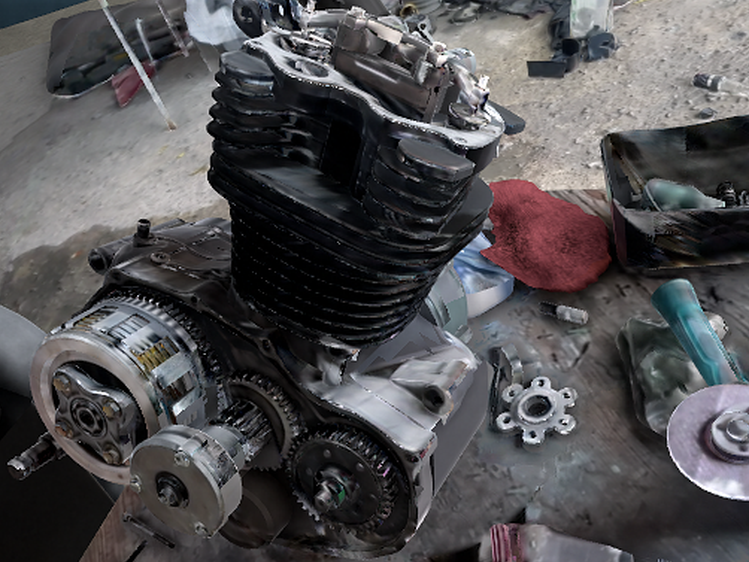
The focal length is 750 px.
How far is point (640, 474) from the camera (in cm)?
59.1
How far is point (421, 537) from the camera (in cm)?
60.2
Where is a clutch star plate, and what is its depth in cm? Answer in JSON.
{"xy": [531, 397], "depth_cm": 65.5}
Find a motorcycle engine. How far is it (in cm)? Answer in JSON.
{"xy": [205, 367], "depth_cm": 50.4}
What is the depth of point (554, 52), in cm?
249.8
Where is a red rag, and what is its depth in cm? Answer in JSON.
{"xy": [525, 242], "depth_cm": 74.8}
